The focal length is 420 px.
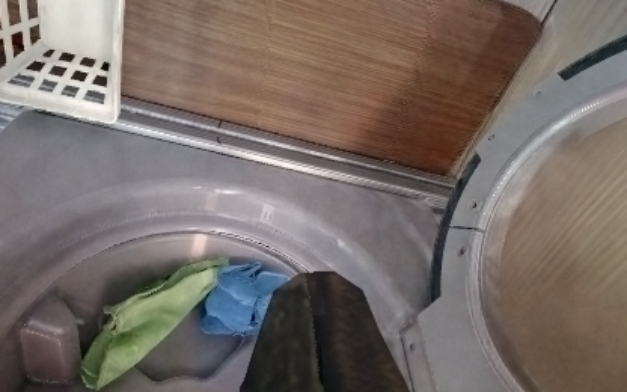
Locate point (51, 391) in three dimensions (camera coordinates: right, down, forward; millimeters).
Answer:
(-177, 130, 287)

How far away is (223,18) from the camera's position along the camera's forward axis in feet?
1.07

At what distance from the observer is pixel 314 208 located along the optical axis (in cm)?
35.1

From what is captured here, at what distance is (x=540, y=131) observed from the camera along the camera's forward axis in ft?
0.86

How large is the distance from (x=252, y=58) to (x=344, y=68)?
0.08 meters

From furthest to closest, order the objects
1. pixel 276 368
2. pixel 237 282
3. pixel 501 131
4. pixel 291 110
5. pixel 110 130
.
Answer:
pixel 291 110 > pixel 110 130 > pixel 237 282 > pixel 501 131 > pixel 276 368

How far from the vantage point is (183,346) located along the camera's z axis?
1.172 ft

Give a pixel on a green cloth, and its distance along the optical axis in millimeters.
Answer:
(174,302), 322 millimeters

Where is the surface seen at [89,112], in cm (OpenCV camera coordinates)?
(-17.4, -6.5, 31.4)

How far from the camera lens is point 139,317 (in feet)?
0.99

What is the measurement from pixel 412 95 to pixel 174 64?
21.3 cm

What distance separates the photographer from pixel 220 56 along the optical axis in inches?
13.69

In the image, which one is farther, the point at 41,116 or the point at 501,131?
the point at 41,116

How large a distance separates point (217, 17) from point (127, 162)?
13.6 cm

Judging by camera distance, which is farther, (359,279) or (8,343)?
(359,279)

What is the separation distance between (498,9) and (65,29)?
1.150ft

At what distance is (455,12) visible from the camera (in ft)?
1.10

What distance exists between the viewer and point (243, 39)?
0.34 meters
